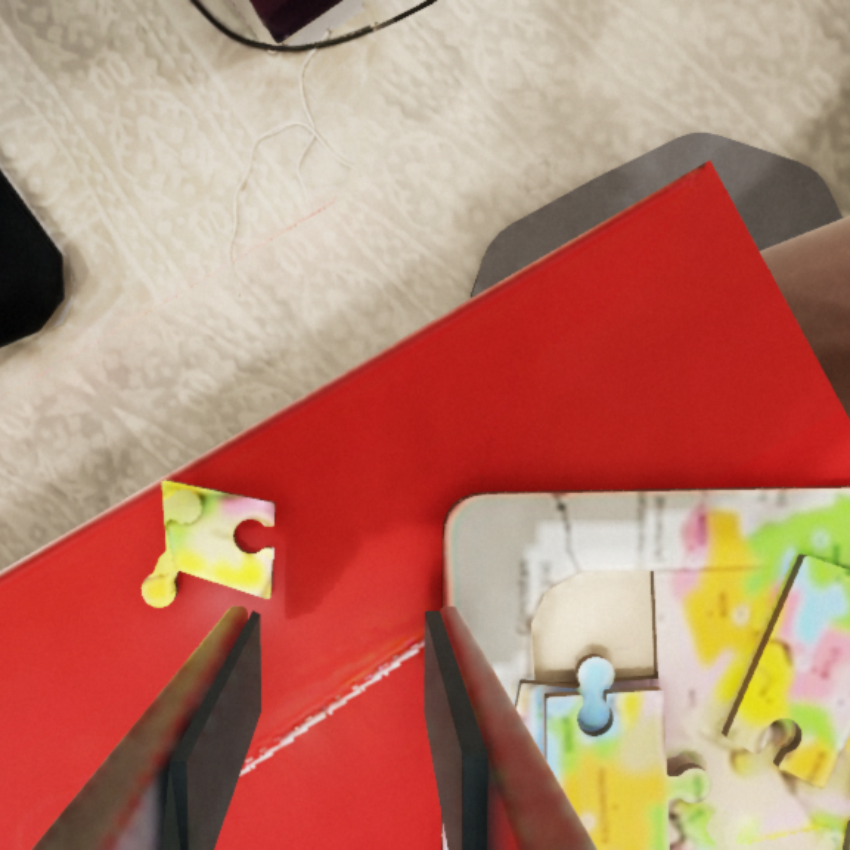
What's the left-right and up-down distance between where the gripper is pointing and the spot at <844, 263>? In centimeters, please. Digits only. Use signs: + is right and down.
[29, -13]
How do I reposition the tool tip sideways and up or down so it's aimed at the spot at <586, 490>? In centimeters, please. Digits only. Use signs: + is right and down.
[6, -3]
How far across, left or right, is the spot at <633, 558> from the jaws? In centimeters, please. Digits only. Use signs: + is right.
7
